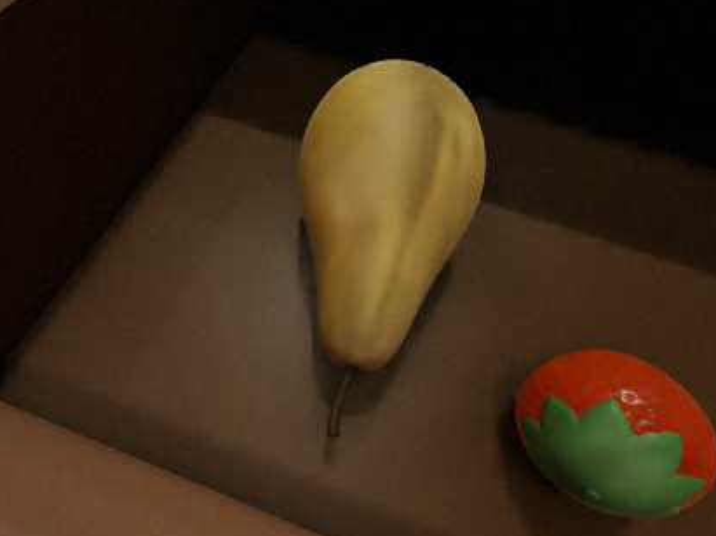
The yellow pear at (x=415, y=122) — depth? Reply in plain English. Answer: The z-distance from the camera to the yellow pear at (x=415, y=122) is 102 mm.
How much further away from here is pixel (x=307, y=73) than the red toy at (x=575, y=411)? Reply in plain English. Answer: The depth offset of pixel (x=307, y=73) relative to the red toy at (x=575, y=411) is 103 mm.
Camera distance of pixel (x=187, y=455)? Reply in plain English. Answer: The picture puts pixel (x=187, y=455) at a depth of 103 mm.
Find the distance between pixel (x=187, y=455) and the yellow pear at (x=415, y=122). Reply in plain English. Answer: Pixel (x=187, y=455) and the yellow pear at (x=415, y=122) sit about 119 mm from each other.
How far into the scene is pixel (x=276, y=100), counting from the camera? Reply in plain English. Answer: From the lens, pixel (x=276, y=100) is about 183 mm away.
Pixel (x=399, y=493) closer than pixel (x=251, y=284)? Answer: yes
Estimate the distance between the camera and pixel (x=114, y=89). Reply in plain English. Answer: Relative to the camera, pixel (x=114, y=89) sits at a depth of 123 mm.
